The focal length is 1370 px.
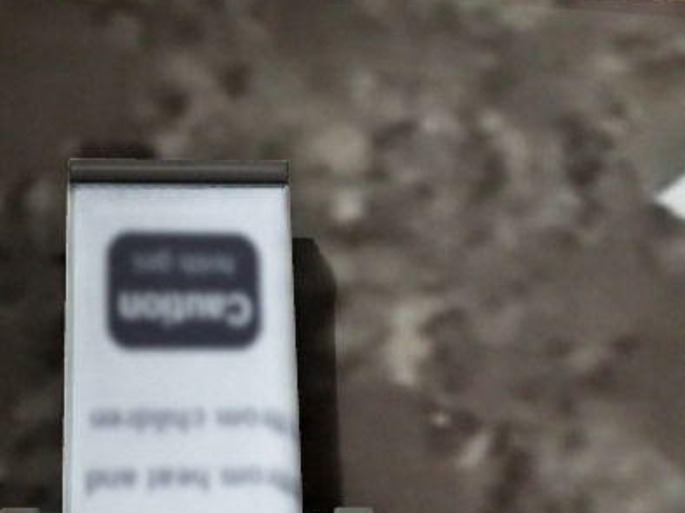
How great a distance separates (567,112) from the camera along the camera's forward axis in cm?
14.6

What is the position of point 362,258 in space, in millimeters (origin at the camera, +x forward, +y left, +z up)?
(143, -2, 0)

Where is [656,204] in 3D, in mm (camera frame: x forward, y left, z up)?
(146, -33, 5)

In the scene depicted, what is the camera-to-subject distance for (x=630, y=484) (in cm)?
14.4

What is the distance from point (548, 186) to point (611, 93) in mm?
12

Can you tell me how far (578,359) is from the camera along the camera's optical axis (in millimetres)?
145

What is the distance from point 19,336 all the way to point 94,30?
3.3cm

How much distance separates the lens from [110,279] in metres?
0.120

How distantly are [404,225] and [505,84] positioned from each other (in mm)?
18

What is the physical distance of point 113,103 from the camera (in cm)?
14.2

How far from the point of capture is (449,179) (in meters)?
0.145

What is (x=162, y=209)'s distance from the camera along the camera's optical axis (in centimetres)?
12.1

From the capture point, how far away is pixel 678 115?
0.483 ft

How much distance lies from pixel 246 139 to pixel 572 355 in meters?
0.041

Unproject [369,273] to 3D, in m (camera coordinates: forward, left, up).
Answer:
(0.143, -0.003, -0.002)

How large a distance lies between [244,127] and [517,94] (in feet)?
0.094

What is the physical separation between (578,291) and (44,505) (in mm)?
60

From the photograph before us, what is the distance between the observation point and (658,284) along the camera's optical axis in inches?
5.74
